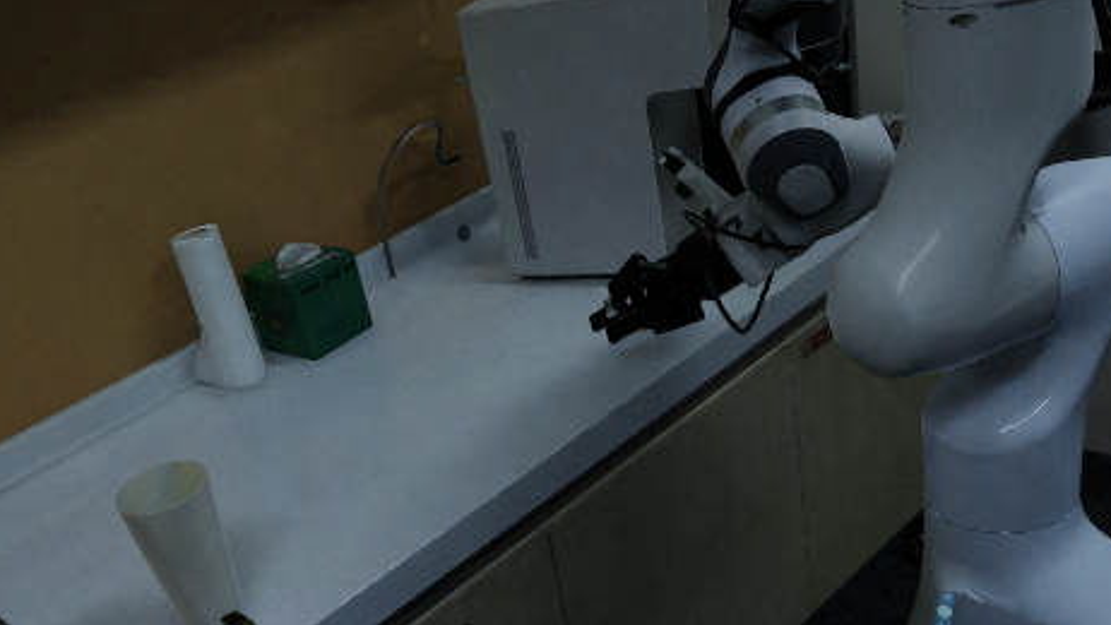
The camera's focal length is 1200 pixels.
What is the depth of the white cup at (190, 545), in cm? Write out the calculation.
True size ≈ 7.4 cm
Edges: (146, 561), (225, 534)
Size in the image = sqrt((225 - 146)^2 + (561 - 534)^2) = 83 px
Distance from the camera = focal length * true size / size in the image = 1200 * 7.4 / 83 = 107.0 cm
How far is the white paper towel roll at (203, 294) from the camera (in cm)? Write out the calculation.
True size ≈ 22.0 cm
Edges: (183, 233), (236, 391)
Size in the image = sqrt((236 - 183)^2 + (391 - 233)^2) = 167 px
Distance from the camera = focal length * true size / size in the image = 1200 * 22.0 / 167 = 158.1 cm
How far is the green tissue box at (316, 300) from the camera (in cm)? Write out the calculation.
True size ≈ 15.7 cm
Edges: (254, 320), (362, 287)
Size in the image = sqrt((362 - 254)^2 + (320 - 287)^2) = 113 px
Distance from the camera = focal length * true size / size in the image = 1200 * 15.7 / 113 = 166.7 cm
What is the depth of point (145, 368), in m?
1.612
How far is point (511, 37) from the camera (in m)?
1.509
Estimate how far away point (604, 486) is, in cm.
137.3
